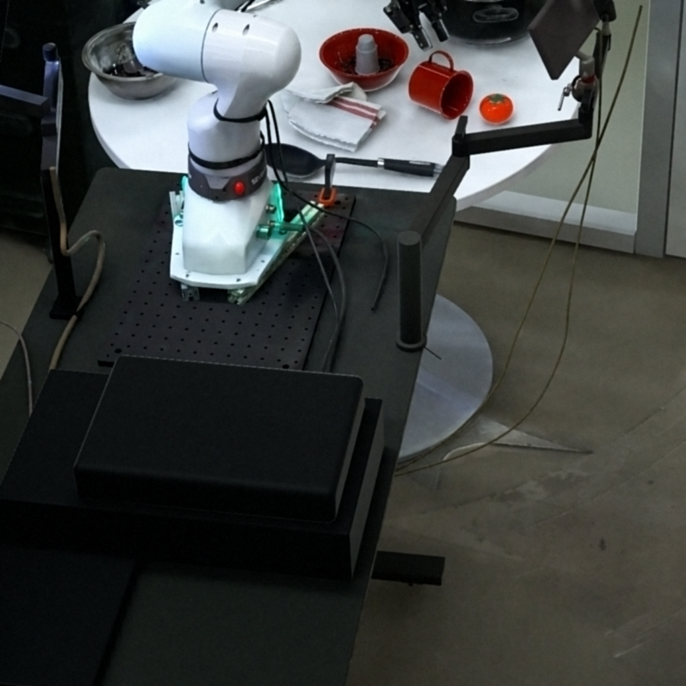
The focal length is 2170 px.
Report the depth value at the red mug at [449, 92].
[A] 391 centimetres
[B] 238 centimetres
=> A
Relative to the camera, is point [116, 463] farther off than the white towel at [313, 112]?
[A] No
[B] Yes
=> A
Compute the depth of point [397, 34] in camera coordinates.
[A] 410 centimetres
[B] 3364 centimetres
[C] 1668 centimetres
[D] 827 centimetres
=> A
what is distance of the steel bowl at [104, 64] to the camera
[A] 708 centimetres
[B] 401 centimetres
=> B
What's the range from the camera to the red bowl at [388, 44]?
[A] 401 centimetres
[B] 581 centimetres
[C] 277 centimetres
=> A
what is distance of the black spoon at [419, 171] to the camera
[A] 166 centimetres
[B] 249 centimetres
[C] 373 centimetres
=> C
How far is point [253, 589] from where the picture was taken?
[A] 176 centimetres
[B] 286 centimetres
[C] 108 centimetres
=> B
